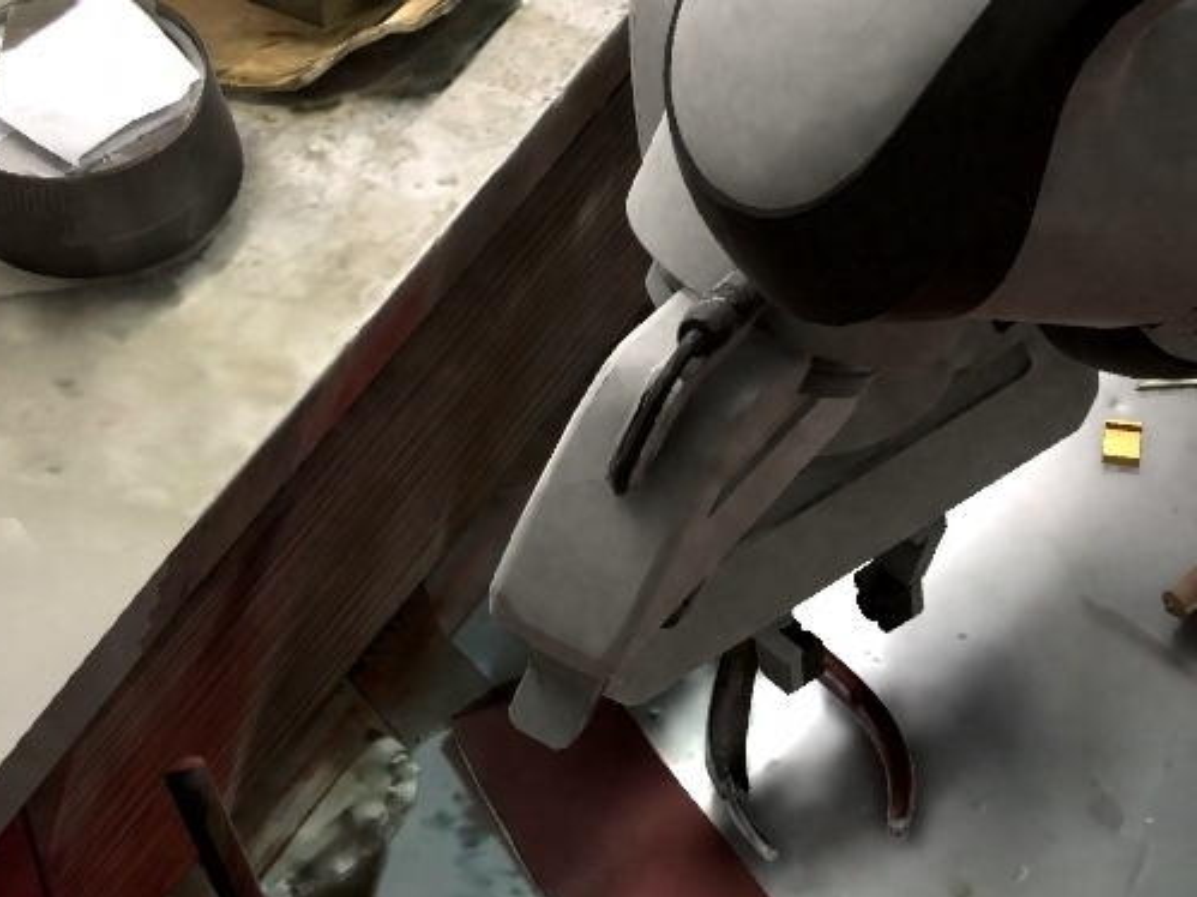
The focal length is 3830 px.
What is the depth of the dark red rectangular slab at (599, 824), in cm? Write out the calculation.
Real size ≈ 6.1 cm
Edges: (523, 869), (676, 779)
Size in the image = √((676 − 523)² + (869 − 779)²) = 178 px
Distance = focal length × real size / size in the image = 3830 × 6.1 / 178 = 131.3 cm
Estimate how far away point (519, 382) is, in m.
1.249
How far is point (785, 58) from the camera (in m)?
0.750
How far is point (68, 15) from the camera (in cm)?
112.4
